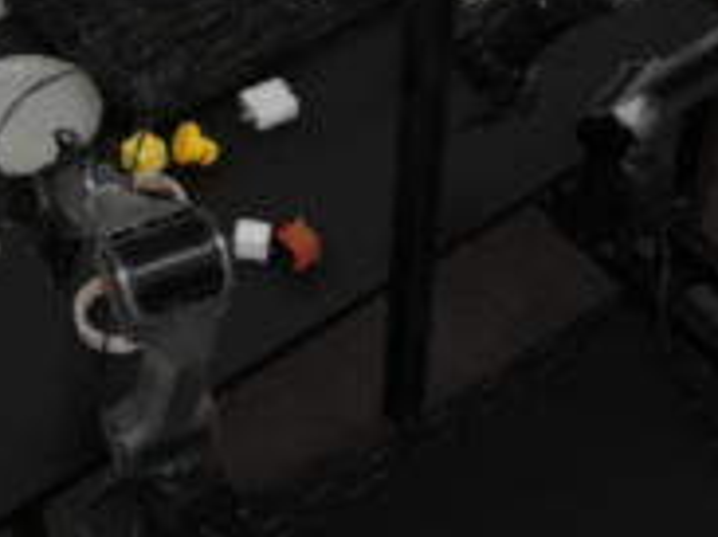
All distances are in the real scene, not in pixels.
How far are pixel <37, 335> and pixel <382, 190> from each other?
1.4ft
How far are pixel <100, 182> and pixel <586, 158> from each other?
2.0ft
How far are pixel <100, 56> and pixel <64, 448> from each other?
1.8ft
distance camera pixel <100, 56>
7.6ft
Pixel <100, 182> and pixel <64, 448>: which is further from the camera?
Pixel <64, 448>
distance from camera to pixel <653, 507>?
6.4ft
